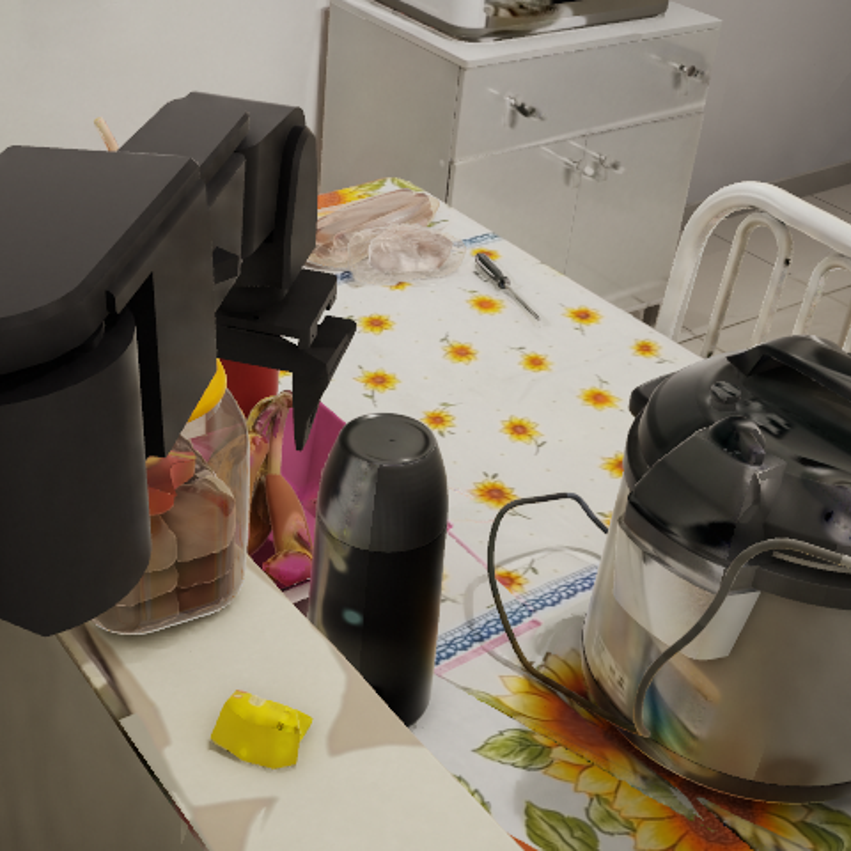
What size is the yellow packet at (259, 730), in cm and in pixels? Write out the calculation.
Real size ~ 5.5 cm
Edge pixels: (220, 716), (299, 746)
Size in the image = sqrt((299 - 220)**2 + (746 - 716)**2) = 85 px
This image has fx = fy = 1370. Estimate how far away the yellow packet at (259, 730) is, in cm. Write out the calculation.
Distance = focal length * real size / size in the image = 1370 * 5.5 / 85 = 88.6 cm
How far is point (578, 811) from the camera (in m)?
1.061
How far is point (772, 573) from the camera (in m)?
0.942
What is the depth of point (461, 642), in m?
1.217
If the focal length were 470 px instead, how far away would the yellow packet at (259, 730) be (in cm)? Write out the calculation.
Distance = focal length * real size / size in the image = 470 * 5.5 / 85 = 30.4 cm
